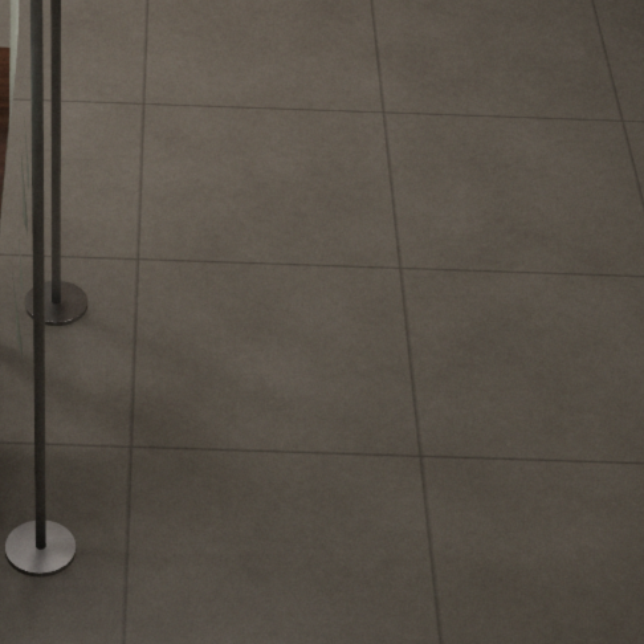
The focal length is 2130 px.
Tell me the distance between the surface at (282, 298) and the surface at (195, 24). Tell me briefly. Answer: Straight line: 1.10 m.
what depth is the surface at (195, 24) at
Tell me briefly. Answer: About 5.56 m from the camera.
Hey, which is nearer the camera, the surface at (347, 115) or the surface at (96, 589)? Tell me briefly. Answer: I'd say the surface at (96, 589).
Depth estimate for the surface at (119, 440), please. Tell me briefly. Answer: About 4.40 m from the camera.
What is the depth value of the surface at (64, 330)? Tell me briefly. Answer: 4.63 m.
